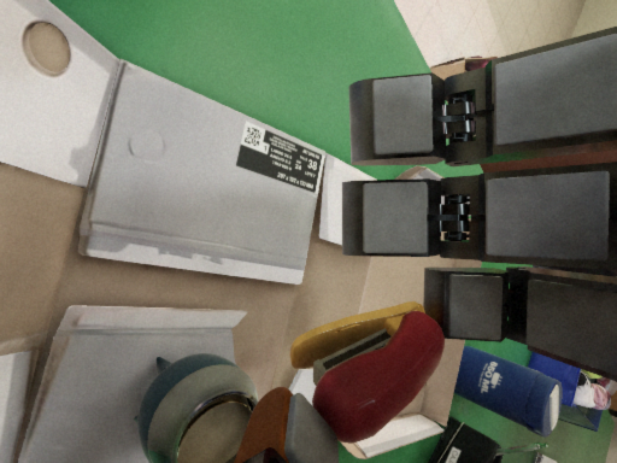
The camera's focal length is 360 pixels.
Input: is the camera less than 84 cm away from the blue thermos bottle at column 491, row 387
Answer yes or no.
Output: yes
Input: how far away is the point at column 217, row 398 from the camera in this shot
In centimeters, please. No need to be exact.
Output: approx. 24 cm
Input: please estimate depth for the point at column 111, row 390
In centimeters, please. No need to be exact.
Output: approx. 26 cm
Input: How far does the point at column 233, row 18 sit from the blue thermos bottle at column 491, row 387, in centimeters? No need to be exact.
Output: approx. 59 cm
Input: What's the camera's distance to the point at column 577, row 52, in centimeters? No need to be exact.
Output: approx. 10 cm
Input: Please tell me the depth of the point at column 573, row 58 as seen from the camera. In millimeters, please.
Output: approx. 103 mm
